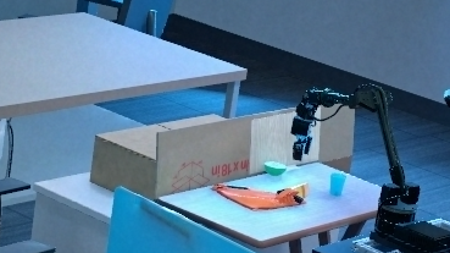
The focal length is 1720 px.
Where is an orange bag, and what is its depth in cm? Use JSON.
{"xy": [253, 196], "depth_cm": 441.4}
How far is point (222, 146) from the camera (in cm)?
449.9
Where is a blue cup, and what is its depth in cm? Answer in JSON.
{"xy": [335, 185], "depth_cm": 452.5}
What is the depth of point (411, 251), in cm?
417.9
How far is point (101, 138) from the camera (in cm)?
467.5
